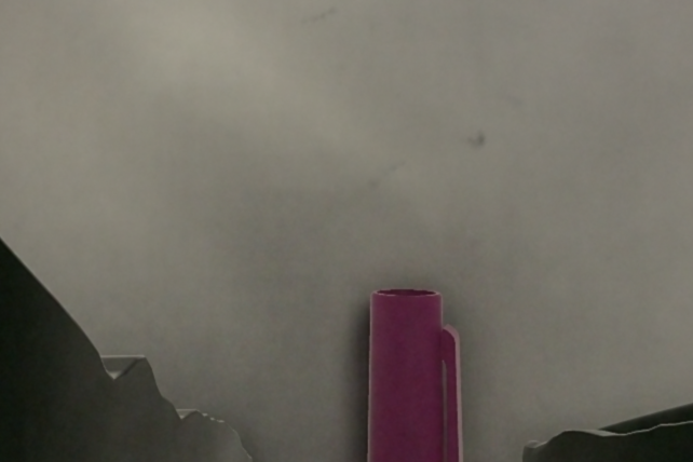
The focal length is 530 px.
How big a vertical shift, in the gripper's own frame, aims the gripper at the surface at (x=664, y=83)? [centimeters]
4.8 cm up.
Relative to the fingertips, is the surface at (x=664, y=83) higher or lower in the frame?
Higher.
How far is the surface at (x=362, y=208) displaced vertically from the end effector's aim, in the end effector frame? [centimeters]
2.8 cm up.
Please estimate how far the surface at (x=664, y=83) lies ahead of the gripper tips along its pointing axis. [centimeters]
2.3 cm.
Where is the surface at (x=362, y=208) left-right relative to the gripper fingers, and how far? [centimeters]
0.2 cm to the left.
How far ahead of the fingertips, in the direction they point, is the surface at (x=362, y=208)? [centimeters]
1.9 cm.
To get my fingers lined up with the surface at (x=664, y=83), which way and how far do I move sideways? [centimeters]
4.7 cm to the right.
